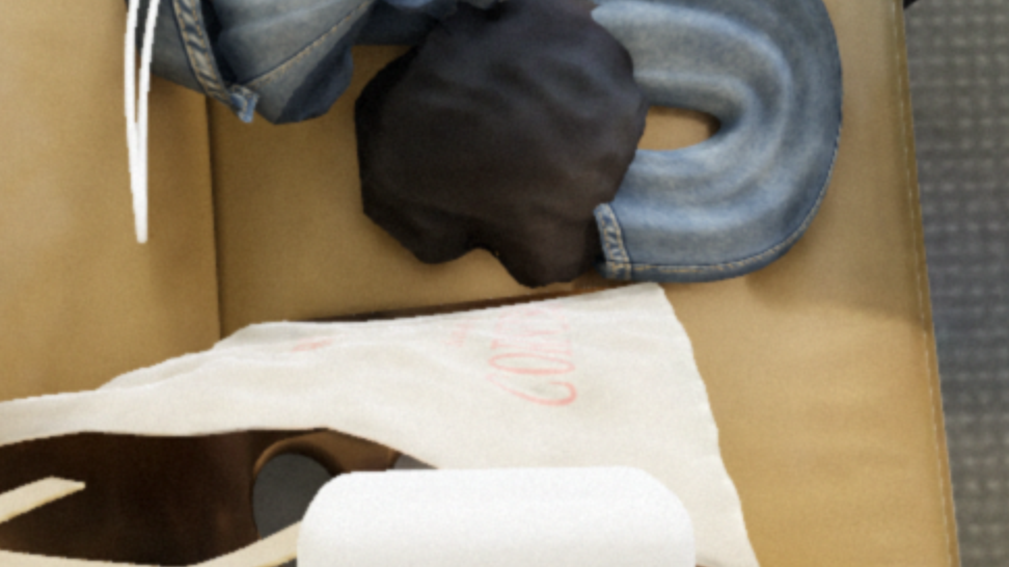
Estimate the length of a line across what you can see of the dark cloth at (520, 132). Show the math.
Physical span ≈ 19.6 cm
Edge pixels: (404, 249), (614, 39)
Apparent span = √((614 − 404)² + (249 − 39)²) = 297 px
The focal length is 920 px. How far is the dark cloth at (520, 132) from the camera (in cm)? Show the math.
Distance = focal length × physical span ÷ apparent span = 920 × 19.6 ÷ 297 = 60.7 cm
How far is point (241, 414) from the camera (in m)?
0.283
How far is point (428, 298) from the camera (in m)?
0.647
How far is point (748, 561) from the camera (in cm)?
25.4
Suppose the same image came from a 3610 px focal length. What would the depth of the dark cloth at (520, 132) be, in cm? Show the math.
Distance = focal length × physical span ÷ apparent span = 3610 × 19.6 ÷ 297 = 238.2 cm
